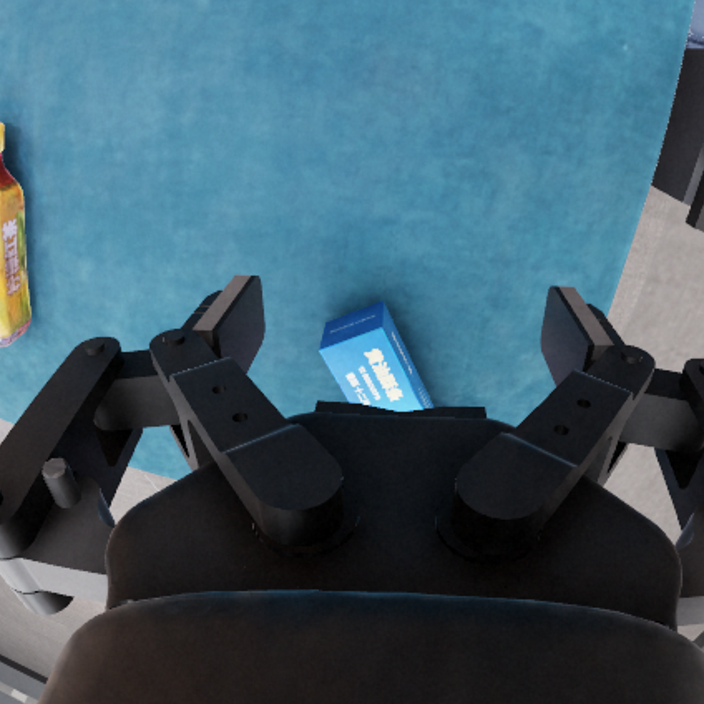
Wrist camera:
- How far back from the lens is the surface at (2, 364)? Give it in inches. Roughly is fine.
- about 20 inches
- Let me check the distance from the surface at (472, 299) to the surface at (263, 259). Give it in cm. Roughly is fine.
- about 18 centimeters
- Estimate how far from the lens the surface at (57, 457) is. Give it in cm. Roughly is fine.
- about 8 centimeters
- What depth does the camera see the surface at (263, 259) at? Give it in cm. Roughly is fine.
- about 40 centimeters
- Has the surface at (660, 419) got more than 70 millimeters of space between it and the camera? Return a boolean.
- true
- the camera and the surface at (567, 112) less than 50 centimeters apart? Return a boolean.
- true
